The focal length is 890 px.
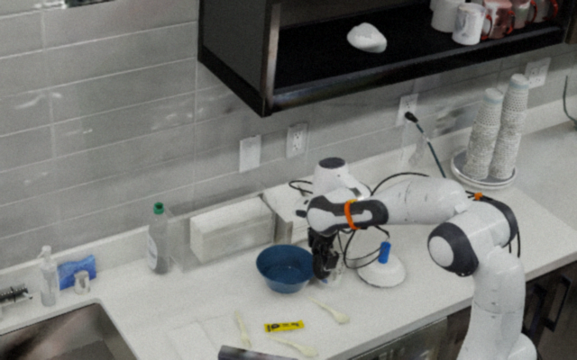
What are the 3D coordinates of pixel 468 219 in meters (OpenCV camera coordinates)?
(0.381, 0.083, 1.889)

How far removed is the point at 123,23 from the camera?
7.181 ft

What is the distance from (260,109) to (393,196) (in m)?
0.391

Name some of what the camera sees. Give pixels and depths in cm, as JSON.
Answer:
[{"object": "round tray", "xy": [502, 184], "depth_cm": 304.2}, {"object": "metal napkin holder", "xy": [284, 227], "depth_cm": 264.9}, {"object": "clear soap dispenser", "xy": [47, 285], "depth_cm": 237.4}, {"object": "blue bowl", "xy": [291, 274], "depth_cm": 260.7}]

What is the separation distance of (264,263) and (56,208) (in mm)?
613

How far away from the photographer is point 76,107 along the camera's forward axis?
2.239 m

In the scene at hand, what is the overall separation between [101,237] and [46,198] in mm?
234

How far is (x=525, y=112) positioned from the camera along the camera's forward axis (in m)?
2.956

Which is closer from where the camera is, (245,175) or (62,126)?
(62,126)

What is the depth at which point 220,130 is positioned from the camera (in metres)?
2.547

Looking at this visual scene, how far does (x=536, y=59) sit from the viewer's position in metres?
3.206

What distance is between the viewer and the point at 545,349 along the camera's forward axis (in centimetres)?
314.8

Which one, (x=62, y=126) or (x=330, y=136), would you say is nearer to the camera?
(x=62, y=126)

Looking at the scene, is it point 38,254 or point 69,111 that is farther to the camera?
point 38,254

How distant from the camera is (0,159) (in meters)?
2.198

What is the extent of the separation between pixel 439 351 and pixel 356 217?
0.824 meters

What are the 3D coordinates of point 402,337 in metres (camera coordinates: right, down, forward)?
(0.320, 0.444, 2.504)

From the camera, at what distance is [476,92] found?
3.110 meters
